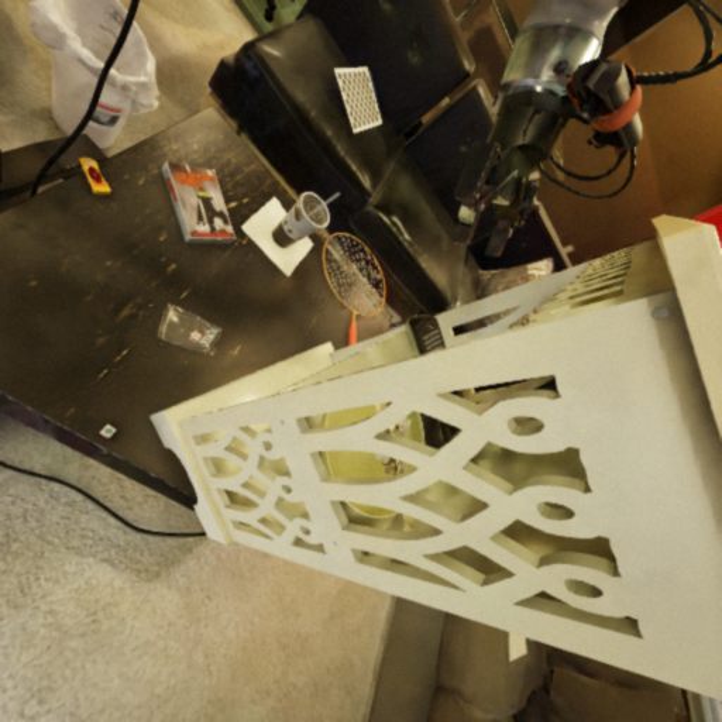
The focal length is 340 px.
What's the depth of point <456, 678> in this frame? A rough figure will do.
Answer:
111 cm
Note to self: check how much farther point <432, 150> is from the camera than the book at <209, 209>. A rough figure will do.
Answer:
81 cm
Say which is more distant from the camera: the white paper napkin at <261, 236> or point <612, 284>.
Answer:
the white paper napkin at <261, 236>
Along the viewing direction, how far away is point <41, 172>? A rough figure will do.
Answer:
70 cm
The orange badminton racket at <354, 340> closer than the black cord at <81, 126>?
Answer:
nope
